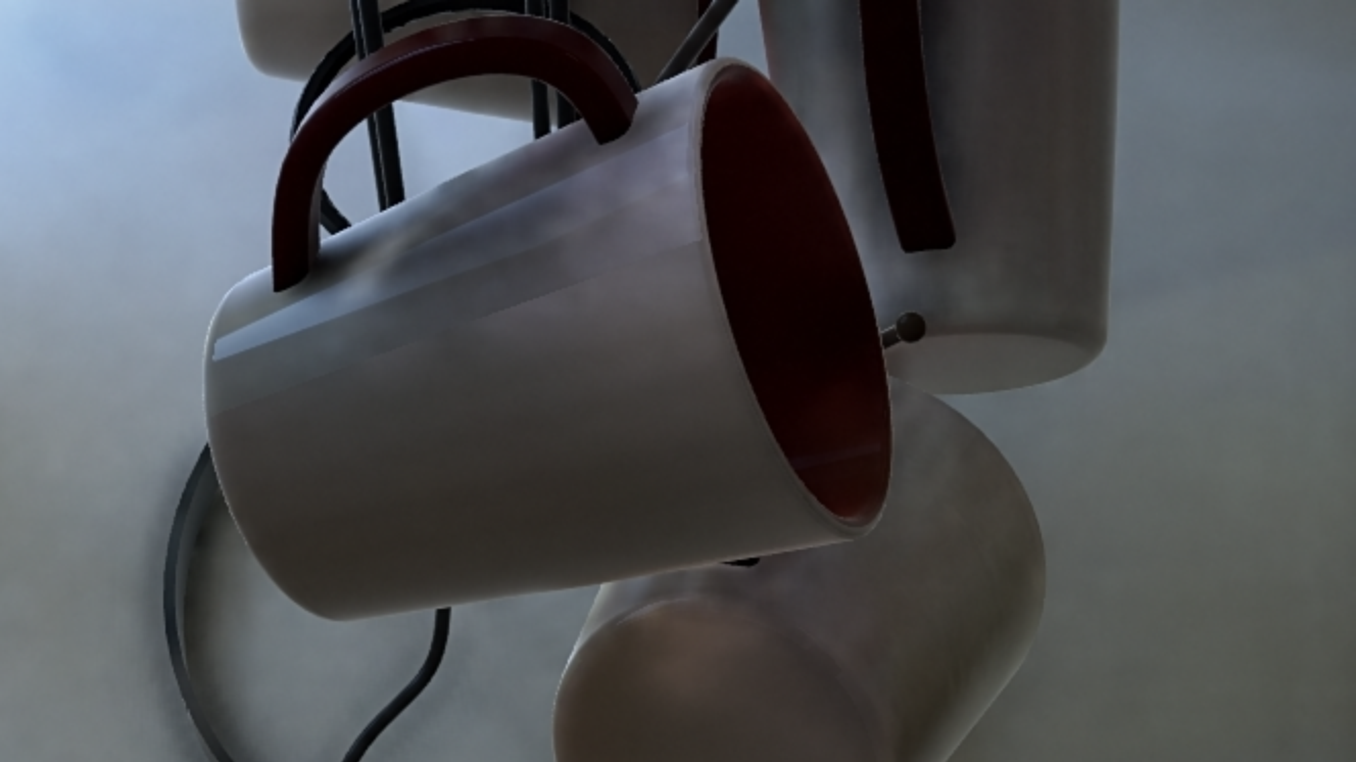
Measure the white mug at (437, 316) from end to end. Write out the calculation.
Actual size ≈ 12.7 cm
Opposite edges: (204, 355), (856, 247)
Size in the image = √((856 - 204)² + (355 - 247)²) = 661 px
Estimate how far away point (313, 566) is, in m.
0.65
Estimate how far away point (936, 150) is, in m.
0.77
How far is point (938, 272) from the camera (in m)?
0.78
